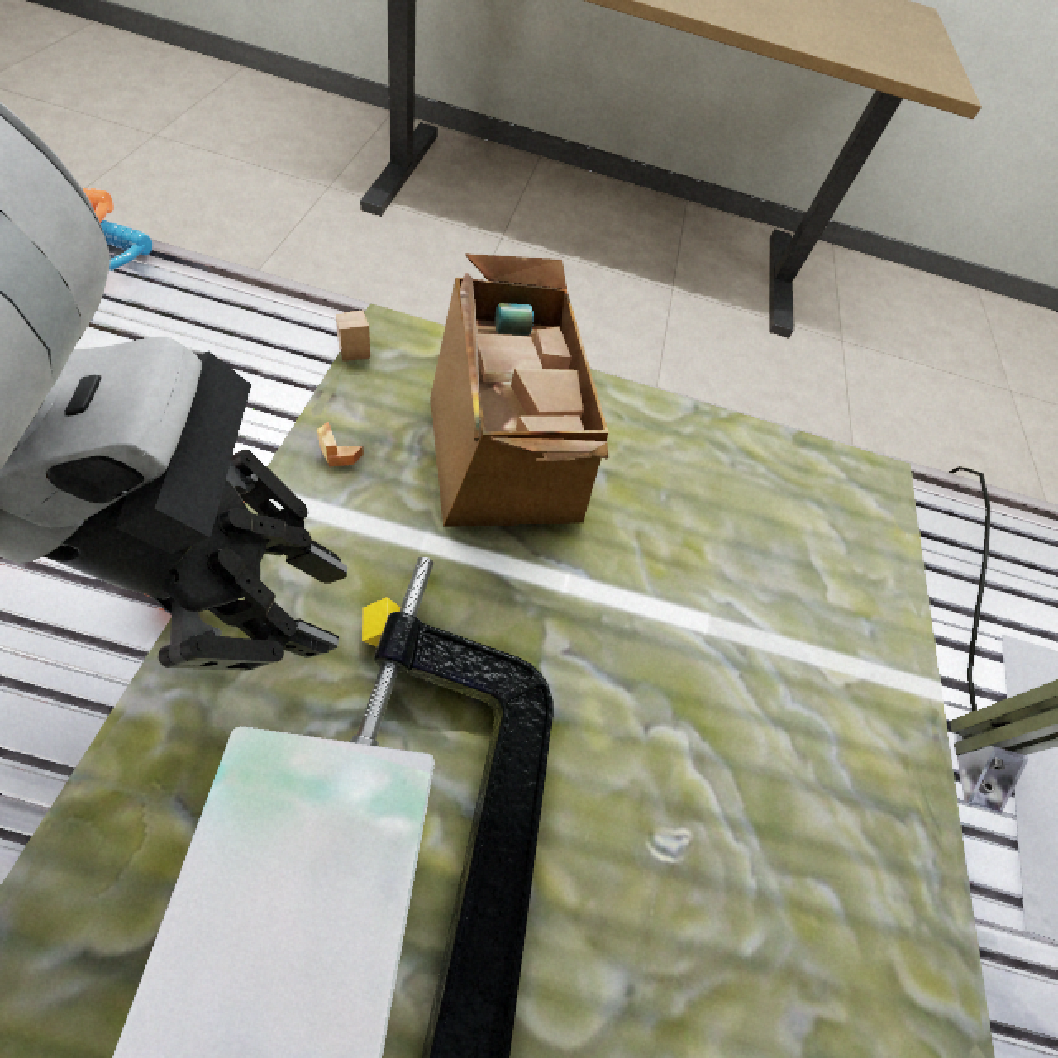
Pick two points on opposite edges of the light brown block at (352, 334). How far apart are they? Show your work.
Actual span ≈ 4.5 cm
Edge pixels: (350, 312), (356, 360)
Span in pixels = √((356 − 350)² + (360 − 312)²) = 48 px
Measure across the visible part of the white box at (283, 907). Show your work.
Actual span ≈ 10.9 cm
Edge pixels: (175, 888), (404, 929)
Span in pixels = √((404 − 175)² + (929 − 888)²) = 233 px
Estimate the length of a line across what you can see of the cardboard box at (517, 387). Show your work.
Actual span ≈ 22.0 cm
Edge pixels: (514, 256), (521, 523)
Span in pixels = √((521 − 514)² + (523 − 256)²) = 267 px
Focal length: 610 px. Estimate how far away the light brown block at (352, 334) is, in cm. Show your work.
Depth = focal length × actual span ÷ span in pixels = 610 × 4.5 ÷ 48 = 57.2 cm
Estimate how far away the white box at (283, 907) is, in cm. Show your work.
Depth = focal length × actual span ÷ span in pixels = 610 × 10.9 ÷ 233 = 28.5 cm
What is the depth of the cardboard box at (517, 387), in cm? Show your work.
Depth = focal length × actual span ÷ span in pixels = 610 × 22.0 ÷ 267 = 50.3 cm
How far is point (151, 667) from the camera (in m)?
0.423
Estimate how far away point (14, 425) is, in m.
0.179
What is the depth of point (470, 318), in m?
0.460
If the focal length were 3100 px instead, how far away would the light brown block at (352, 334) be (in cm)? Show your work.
Depth = focal length × actual span ÷ span in pixels = 3100 × 4.5 ÷ 48 = 290.6 cm
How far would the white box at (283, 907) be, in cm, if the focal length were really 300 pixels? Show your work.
Depth = focal length × actual span ÷ span in pixels = 300 × 10.9 ÷ 233 = 14.0 cm
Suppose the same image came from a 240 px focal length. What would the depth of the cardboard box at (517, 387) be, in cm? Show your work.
Depth = focal length × actual span ÷ span in pixels = 240 × 22.0 ÷ 267 = 19.8 cm
